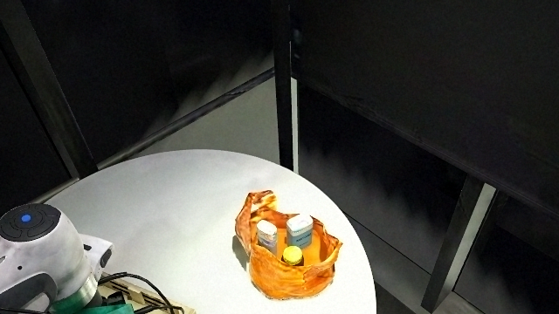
> Do you think pixel (271, 187) or pixel (491, 200) is closer to the camera?
pixel (271, 187)
> distance from camera to pixel (364, 276) in cm?
103
> Depth reading at pixel (449, 312) in cm?
205
> How far off is pixel (491, 200) from pixel (265, 187) in cm?
93
> Between pixel (199, 275) and pixel (265, 187), which is at greater depth?
pixel (265, 187)
> How much distance lies between pixel (364, 276) and pixel (135, 222), point to point in cm?
58
